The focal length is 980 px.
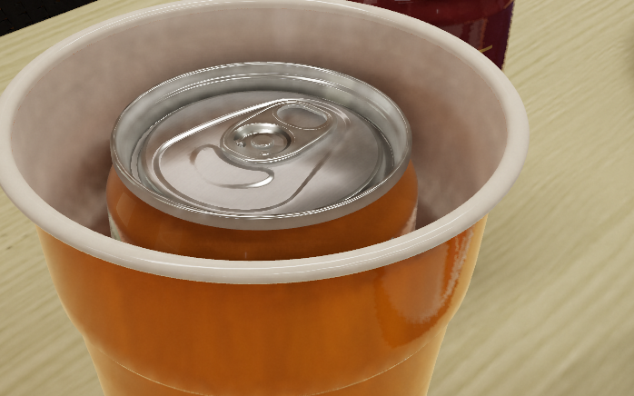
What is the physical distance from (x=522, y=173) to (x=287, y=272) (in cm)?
24.7

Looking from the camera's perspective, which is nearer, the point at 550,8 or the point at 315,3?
the point at 315,3

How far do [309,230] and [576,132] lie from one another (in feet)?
0.847

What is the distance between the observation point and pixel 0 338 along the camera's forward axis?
291 millimetres

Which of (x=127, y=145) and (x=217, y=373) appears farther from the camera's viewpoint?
(x=127, y=145)

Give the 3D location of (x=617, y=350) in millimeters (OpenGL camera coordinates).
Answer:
(90, -46, -291)

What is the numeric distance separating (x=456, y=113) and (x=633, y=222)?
0.569ft

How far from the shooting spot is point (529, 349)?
0.955 ft

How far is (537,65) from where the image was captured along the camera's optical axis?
436 mm

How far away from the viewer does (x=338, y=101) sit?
195mm

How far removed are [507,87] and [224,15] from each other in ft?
0.210

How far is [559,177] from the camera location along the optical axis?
1.198ft

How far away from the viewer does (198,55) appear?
0.209m

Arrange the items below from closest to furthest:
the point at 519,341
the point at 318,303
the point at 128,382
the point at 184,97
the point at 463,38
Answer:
the point at 318,303 < the point at 128,382 < the point at 184,97 < the point at 463,38 < the point at 519,341

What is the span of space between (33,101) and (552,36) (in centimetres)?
33.1

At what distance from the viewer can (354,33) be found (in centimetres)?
20.6

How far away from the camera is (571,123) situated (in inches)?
15.61

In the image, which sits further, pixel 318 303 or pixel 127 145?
pixel 127 145

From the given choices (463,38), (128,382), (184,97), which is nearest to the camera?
(128,382)

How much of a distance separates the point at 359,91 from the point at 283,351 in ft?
0.204

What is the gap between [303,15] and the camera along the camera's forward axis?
20.7 cm

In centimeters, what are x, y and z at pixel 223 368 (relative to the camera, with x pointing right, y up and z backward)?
(-1.5, -2.7, -15.2)

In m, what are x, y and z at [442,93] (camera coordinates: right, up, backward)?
(0.025, 0.021, -0.196)
